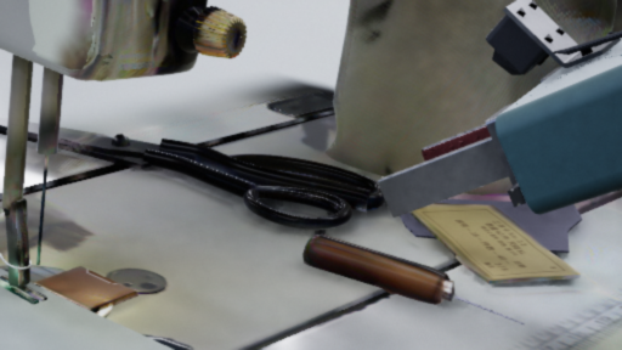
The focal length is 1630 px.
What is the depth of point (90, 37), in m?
0.596
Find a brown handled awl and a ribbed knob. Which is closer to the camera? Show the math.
Brown handled awl: at (332, 255), depth ≈ 73.3 cm
Ribbed knob: at (227, 39), depth ≈ 61.9 cm
Comparison: 61.9 < 73.3
Closer to the camera: ribbed knob
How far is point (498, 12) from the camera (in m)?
0.836
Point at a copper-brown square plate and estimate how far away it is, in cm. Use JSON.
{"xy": [69, 282], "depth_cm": 68.1}
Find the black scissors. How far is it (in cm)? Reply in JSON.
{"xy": [349, 186], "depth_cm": 81.6}
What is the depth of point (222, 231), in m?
0.766
